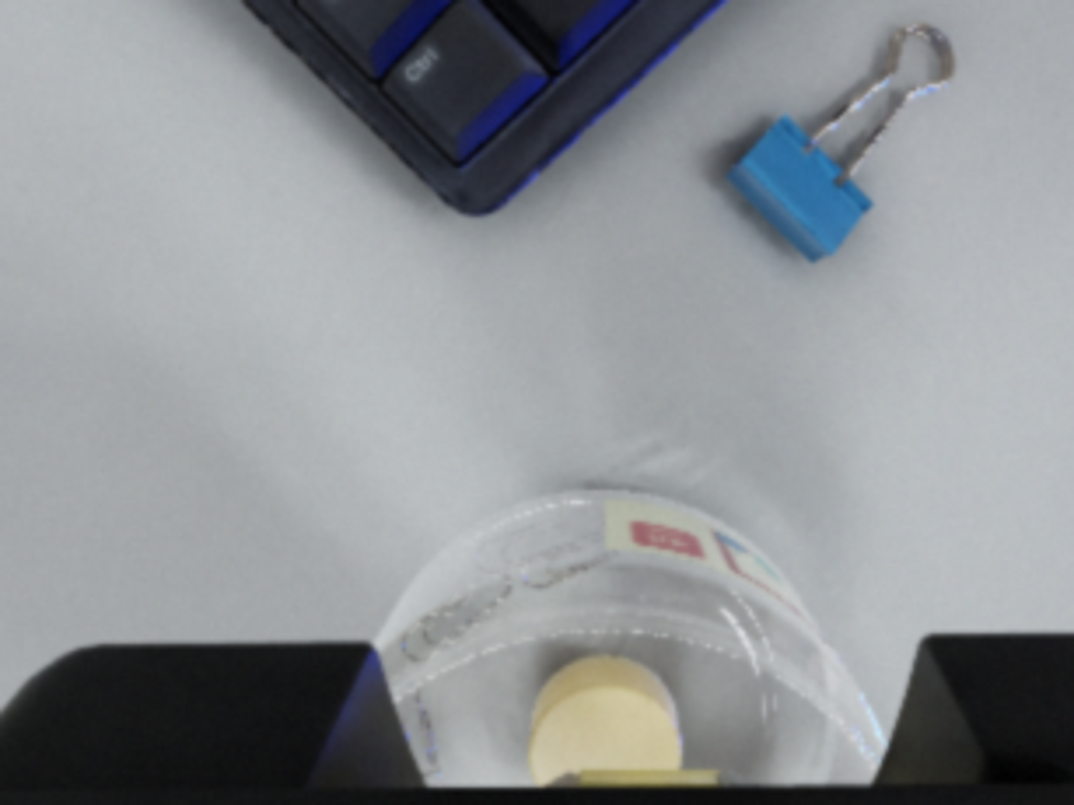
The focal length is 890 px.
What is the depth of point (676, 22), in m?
0.16
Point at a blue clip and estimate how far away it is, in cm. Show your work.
Location: (809, 208)
Edges: (769, 221), (949, 42)
Size in the image = sqrt((949 - 769)^2 + (221 - 42)^2) = 254 px
True size: about 5.0 cm
Depth = focal length * true size / size in the image = 890 * 5.0 / 254 = 17.5 cm
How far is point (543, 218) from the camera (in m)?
0.18
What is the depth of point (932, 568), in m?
0.20
